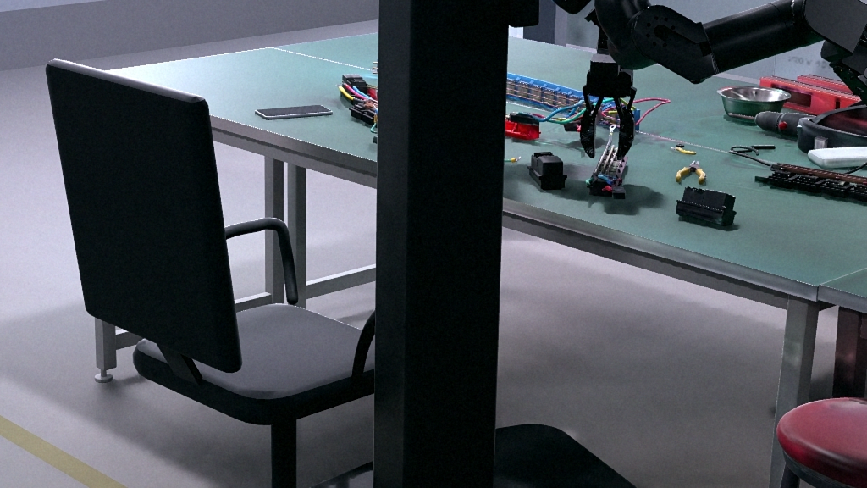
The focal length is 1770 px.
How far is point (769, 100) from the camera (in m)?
3.802
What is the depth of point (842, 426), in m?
2.502
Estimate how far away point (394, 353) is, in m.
2.840
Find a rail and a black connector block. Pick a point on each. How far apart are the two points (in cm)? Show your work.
Rail: at (367, 116), depth ≈ 361.8 cm
Black connector block: at (714, 204), depth ≈ 295.5 cm
Offset in the image plane ≈ 63.5 cm
Depth offset = 361.8 − 295.5 = 66.3 cm
Total distance = √(offset in the image plane² + depth offset²) = √(63.5² + 66.3²) = 91.8 cm
